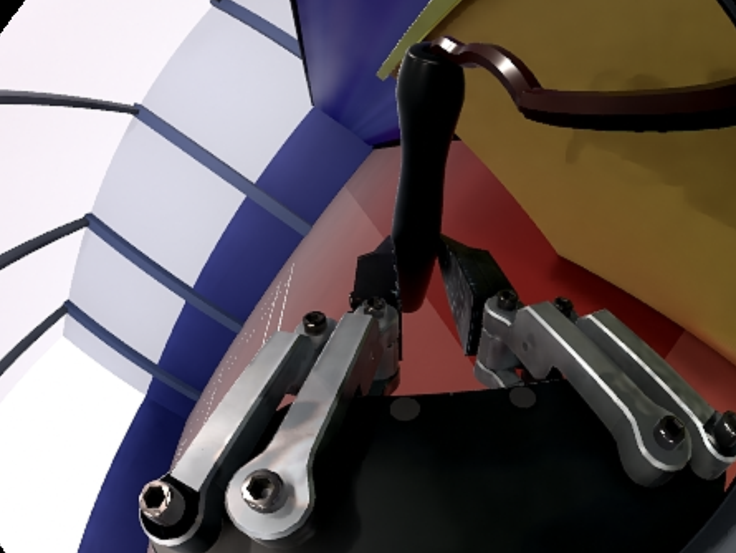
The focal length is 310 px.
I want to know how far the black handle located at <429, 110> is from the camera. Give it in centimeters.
6.0 cm.

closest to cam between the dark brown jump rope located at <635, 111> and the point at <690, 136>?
The dark brown jump rope located at <635, 111>.

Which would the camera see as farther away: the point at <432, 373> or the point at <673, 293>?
The point at <432, 373>.

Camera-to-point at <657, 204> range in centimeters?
28.8 cm.

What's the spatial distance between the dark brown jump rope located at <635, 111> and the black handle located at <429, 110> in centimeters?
4.7 cm.

